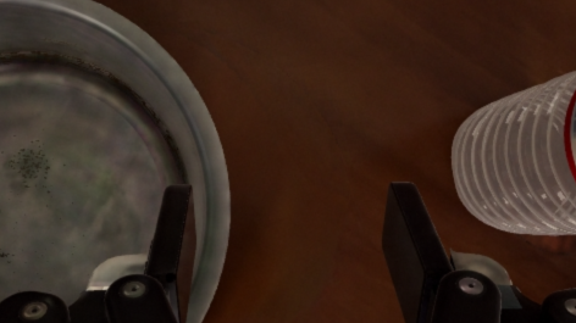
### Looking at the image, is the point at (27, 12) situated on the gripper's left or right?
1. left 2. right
1. left

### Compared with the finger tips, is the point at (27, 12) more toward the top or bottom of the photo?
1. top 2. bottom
1. top

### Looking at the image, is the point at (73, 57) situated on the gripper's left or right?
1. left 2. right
1. left

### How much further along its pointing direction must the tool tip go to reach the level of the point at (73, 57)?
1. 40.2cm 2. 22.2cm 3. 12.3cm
3. 12.3cm

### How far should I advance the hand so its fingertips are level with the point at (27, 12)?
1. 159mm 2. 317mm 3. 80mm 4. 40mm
3. 80mm

